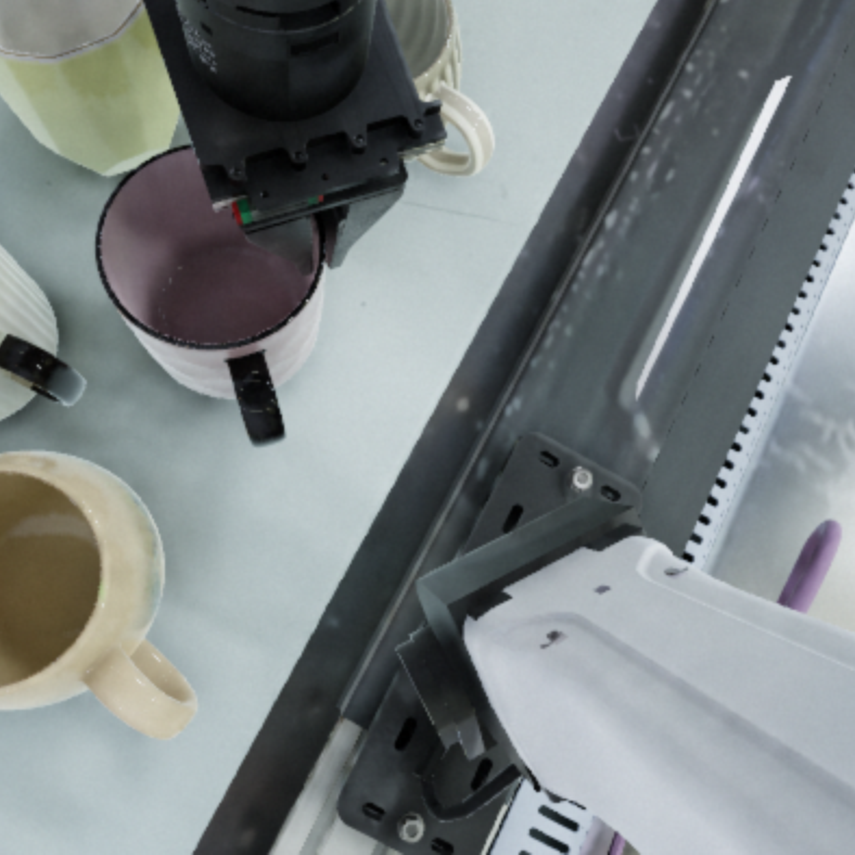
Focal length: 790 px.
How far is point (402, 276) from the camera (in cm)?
41.8
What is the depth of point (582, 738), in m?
0.172
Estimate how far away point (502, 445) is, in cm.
40.6
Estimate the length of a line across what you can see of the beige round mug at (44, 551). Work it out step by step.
Real span ~ 9.5 cm
Edge pixels: (17, 709), (61, 453)
Apparent span = sqrt((61 - 17)**2 + (709 - 453)**2) = 260 px
